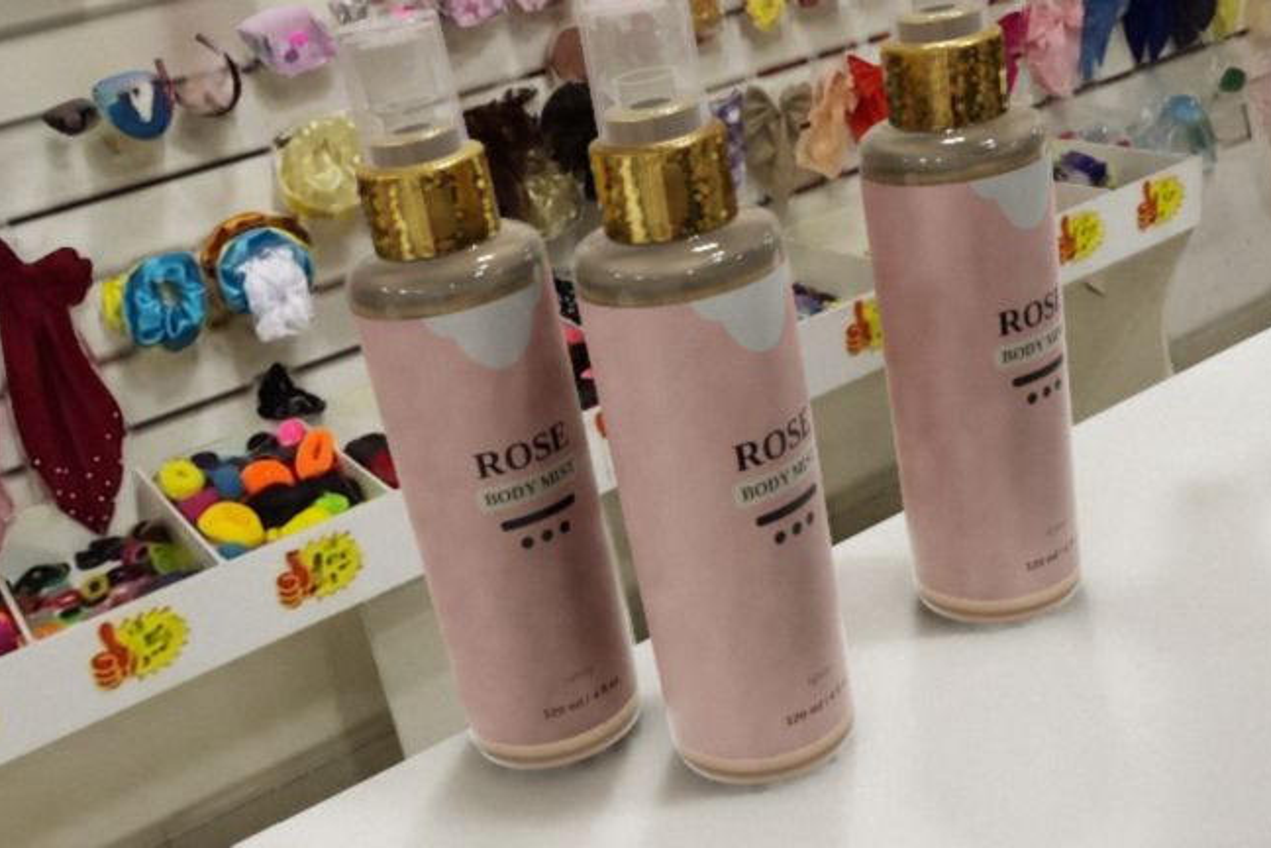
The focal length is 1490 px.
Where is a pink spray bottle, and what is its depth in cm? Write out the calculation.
Position in the image: (746, 629)
Endpoints: (614, 473), (813, 435)
Apparent span = √((813 − 614)² + (473 − 435)²) = 203 px
Physical span ≈ 4.1 cm
Distance = focal length × physical span / apparent span = 1490 × 4.1 / 203 = 30.1 cm
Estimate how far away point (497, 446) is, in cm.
30.3
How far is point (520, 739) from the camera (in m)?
0.332
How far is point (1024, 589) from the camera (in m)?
0.352
